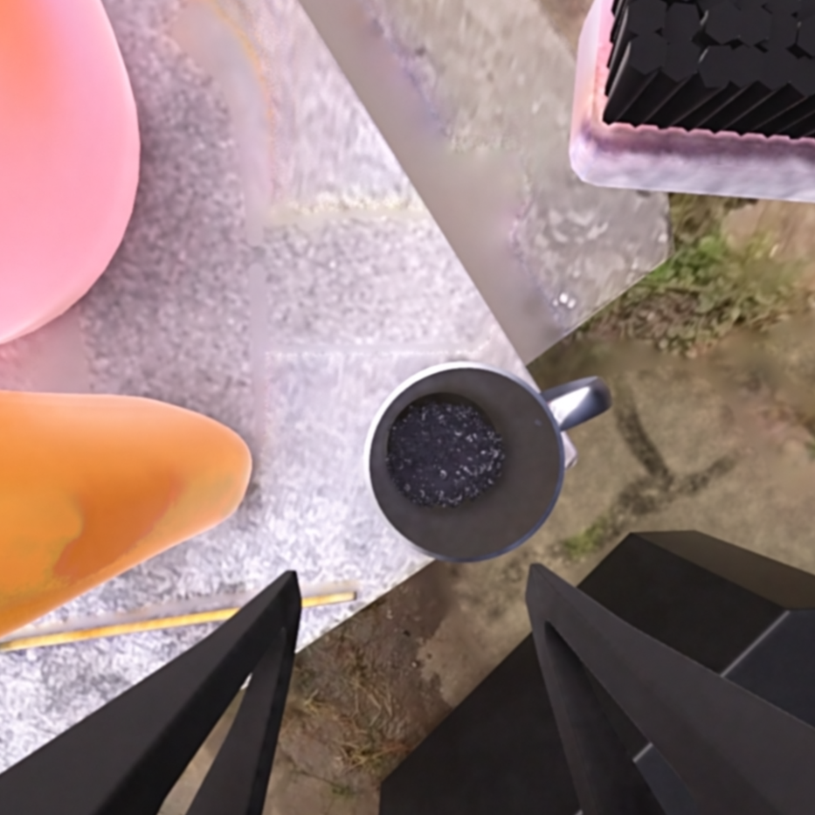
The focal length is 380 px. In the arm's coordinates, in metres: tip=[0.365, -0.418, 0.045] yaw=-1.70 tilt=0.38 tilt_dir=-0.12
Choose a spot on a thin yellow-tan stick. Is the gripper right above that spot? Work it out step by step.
Thin yellow-tan stick: at (31, 643)
Going straight down, the gripper lands at: (409, 499)
Error right in the picture ≈ -0.247 m
Error up in the picture ≈ -0.092 m
Picture right, in the arm's axes = (cos(yaw), sin(yaw)) = (cos(-1.70), sin(-1.70)) = (-0.129, -0.992)
Picture up, in the arm's axes = (-sin(yaw), cos(yaw)) = (0.992, -0.129)
Move = error right × picture right + error up × picture up = -0.247 × (-0.129, -0.992) + (-0.092) × (0.992, -0.129) = (-0.059, 0.257) m
Target = tip + move = (0.365, -0.418) + (-0.059, 0.257) = (0.306, -0.161) m
Distance to move = √((-0.059)² + 0.257²) = 0.264 m
Lined up (within 0.02 m)? 0.264 ≥ 0.02, so no
